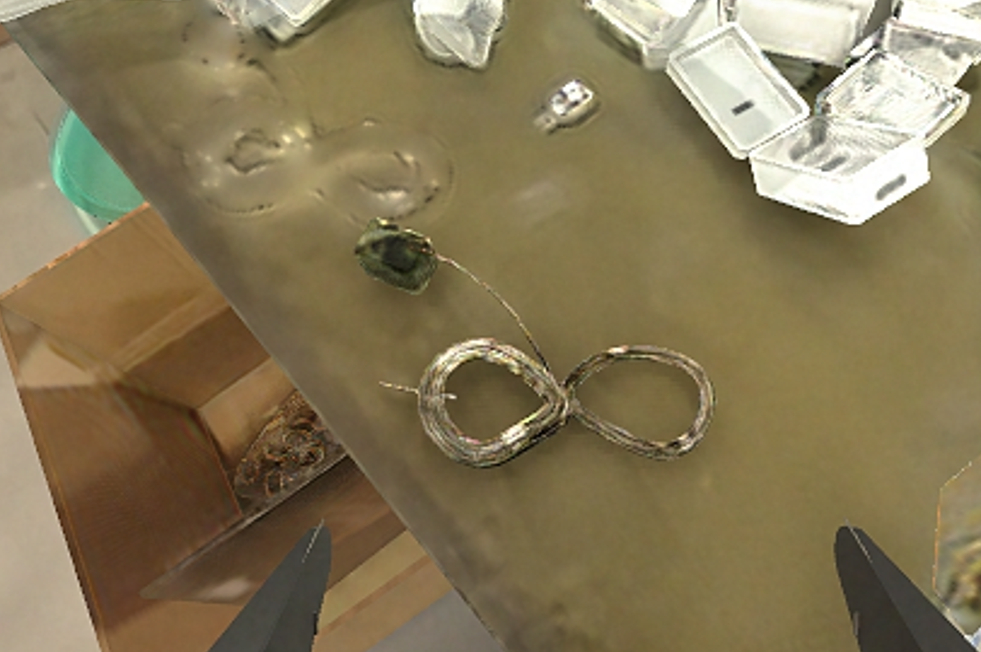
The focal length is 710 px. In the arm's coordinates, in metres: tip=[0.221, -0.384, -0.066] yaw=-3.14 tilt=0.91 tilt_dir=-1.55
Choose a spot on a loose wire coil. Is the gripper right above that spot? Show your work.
Loose wire coil: pixel (380, 254)
Where the gripper would land: (573, 534)
Error right in the picture ≈ -0.035 m
Error up in the picture ≈ 0.048 m
Picture right, in the arm's axes = (cos(yaw), sin(yaw)) = (cos(-3.14), sin(-3.14)) = (-1.000, -0.002)
Picture up, in the arm's axes = (-sin(yaw), cos(yaw)) = (0.002, -1.000)
Move = error right × picture right + error up × picture up = -0.035 × (-1.000, -0.002) + 0.048 × (0.002, -1.000) = (0.035, -0.048) m
New position = tip + move = (0.221, -0.384) + (0.035, -0.048) = (0.256, -0.432) m
Distance to move = √(0.035² + (-0.048)²) = 0.059 m
Lined up (within 0.02 m)? 0.059 ≥ 0.02, so no
